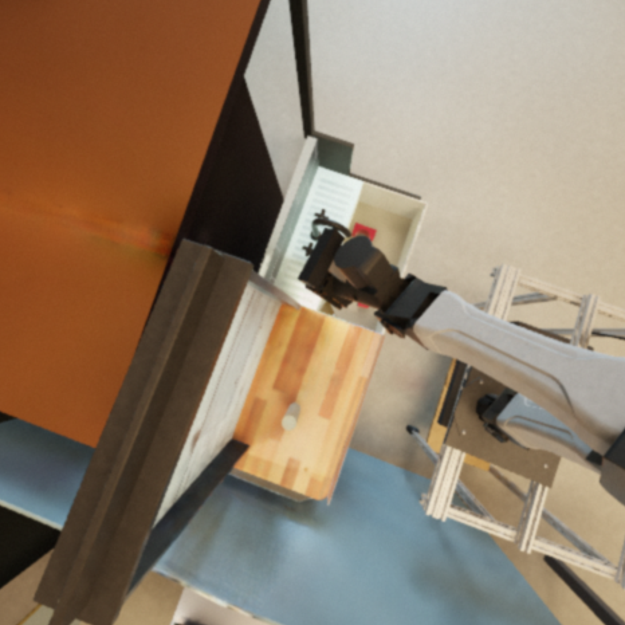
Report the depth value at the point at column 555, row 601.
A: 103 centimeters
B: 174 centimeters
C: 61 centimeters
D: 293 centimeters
A
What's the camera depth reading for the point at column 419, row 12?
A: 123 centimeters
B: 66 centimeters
A
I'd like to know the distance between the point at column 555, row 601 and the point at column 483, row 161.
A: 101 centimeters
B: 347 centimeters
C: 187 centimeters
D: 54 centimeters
C
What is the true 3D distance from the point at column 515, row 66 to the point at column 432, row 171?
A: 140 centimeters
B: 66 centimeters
B
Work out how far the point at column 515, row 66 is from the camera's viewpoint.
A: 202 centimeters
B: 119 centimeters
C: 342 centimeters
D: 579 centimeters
B
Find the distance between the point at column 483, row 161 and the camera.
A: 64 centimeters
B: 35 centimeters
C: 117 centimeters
C
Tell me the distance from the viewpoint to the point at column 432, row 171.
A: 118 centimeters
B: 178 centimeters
A
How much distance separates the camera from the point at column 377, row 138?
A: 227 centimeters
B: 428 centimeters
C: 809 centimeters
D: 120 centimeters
D
